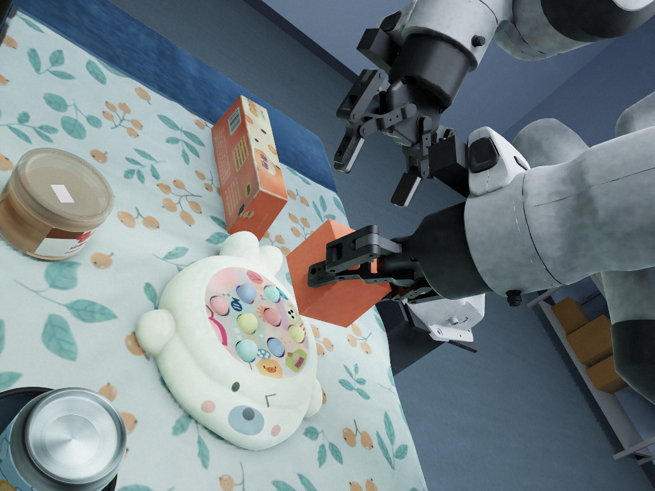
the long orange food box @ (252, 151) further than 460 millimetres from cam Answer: yes
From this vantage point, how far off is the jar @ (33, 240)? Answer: 468 millimetres
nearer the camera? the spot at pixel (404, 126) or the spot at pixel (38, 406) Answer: the spot at pixel (38, 406)
